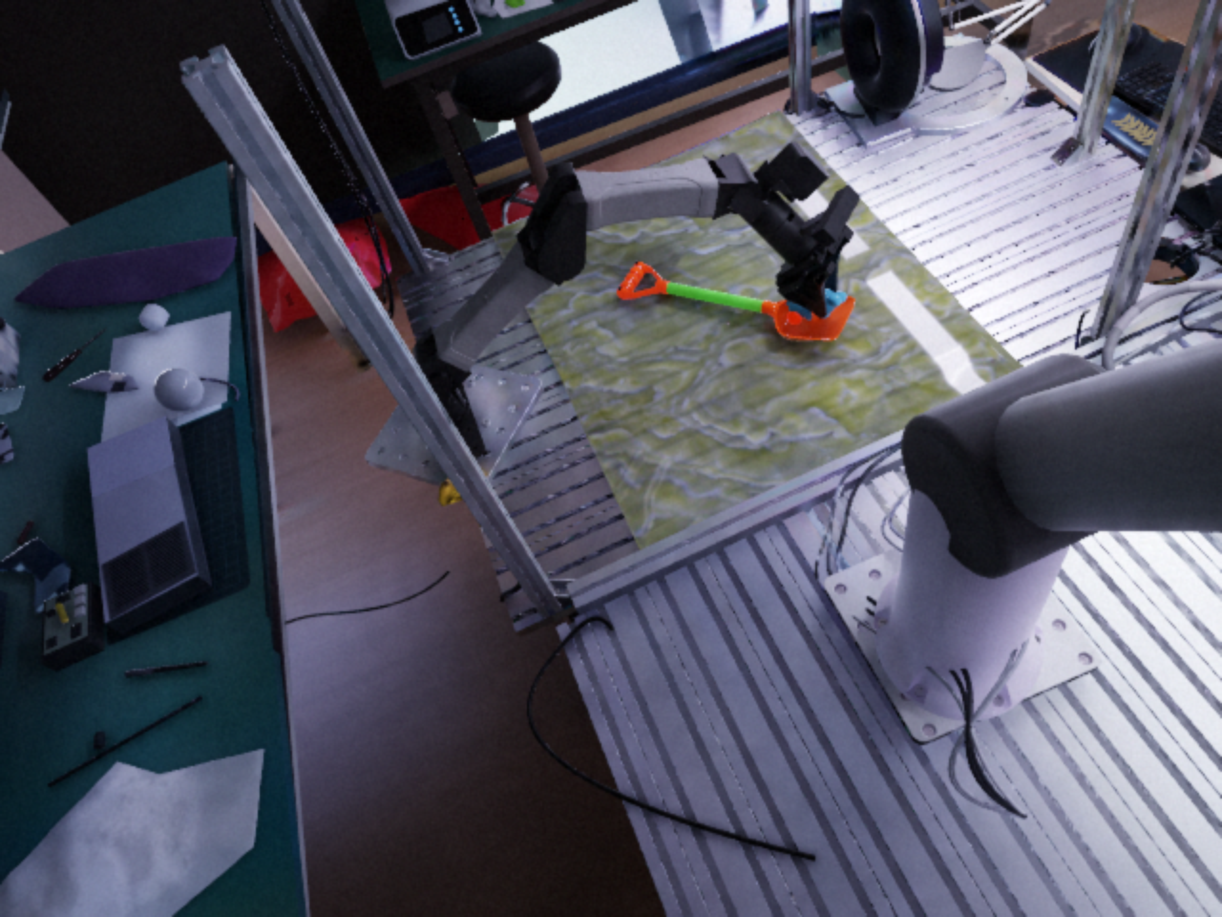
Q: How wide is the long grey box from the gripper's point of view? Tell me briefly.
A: Approximately 0.16 metres.
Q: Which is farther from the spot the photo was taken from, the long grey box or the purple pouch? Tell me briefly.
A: The purple pouch, by depth.
